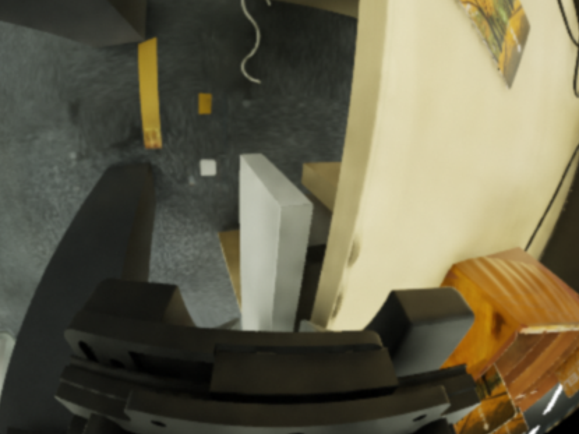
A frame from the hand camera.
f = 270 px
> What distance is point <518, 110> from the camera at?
Roughly 11.1 cm from the viewpoint.
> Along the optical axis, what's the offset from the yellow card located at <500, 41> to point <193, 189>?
Point <193, 189> sits 73.3 cm further back.
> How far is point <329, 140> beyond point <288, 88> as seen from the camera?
Approximately 14.1 cm.
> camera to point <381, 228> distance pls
It's 10.7 cm away.
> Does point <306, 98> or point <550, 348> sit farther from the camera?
Probably point <306, 98>.
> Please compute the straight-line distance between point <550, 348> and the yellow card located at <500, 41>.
I'd say 23.0 cm.
